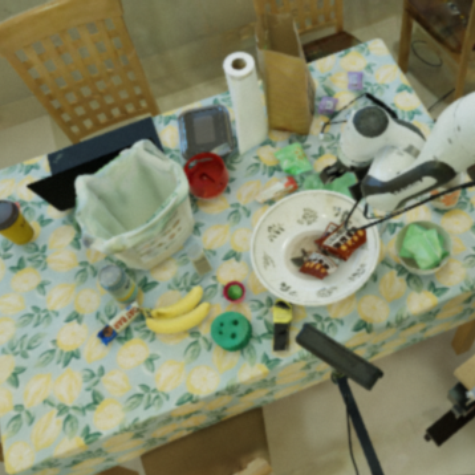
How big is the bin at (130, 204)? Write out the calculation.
Real size ≈ 28.4 cm
Opposite edges: (82, 241), (186, 180)
Size in pixels = √((186 − 82)² + (241 − 180)²) = 121 px
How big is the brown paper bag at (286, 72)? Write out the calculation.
Real size ≈ 33.2 cm
Opposite edges: (277, 14), (296, 135)
Size in pixels = √((296 − 277)² + (135 − 14)²) = 122 px
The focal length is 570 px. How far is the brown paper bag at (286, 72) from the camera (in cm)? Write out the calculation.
Depth = focal length × real size / size in pixels = 570 × 33.2 / 122 = 155.1 cm
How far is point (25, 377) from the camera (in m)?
1.435
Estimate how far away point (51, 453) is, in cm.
134.6
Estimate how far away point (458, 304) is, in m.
1.517
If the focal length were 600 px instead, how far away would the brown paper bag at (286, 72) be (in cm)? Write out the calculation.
Depth = focal length × real size / size in pixels = 600 × 33.2 / 122 = 163.3 cm
